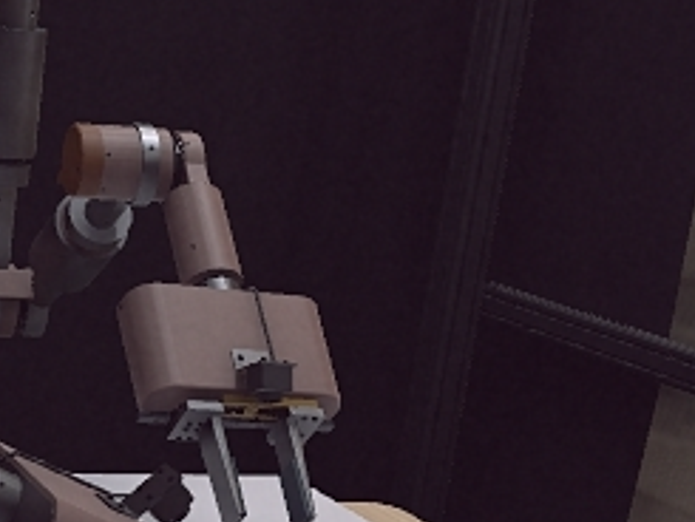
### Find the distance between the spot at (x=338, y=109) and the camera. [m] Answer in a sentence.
Relative to the camera, the spot at (x=338, y=109) sits at a depth of 2.58 m.

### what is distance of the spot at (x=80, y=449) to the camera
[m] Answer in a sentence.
The spot at (x=80, y=449) appears at a camera distance of 2.29 m.

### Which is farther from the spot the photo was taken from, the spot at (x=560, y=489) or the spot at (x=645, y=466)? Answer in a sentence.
Comparing the spot at (x=645, y=466) and the spot at (x=560, y=489), the more distant object is the spot at (x=645, y=466).

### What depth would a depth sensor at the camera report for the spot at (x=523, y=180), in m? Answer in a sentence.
The camera sees the spot at (x=523, y=180) at a depth of 2.40 m.

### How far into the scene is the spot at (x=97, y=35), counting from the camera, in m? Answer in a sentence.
The camera depth at the spot at (x=97, y=35) is 2.19 m.

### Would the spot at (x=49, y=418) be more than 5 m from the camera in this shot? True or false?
false

